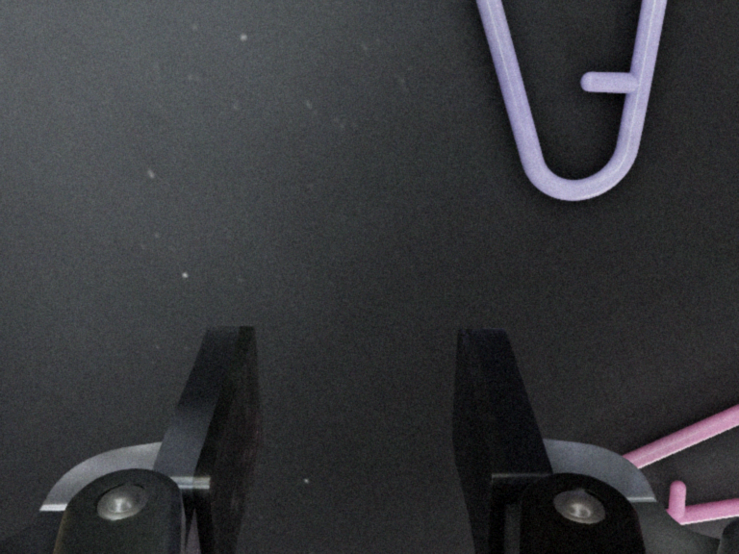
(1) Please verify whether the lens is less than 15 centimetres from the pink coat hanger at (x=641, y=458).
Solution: nope
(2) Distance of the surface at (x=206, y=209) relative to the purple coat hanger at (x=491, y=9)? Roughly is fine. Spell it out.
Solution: eleven centimetres
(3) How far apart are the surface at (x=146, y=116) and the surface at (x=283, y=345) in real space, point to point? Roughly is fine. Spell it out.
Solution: nine centimetres
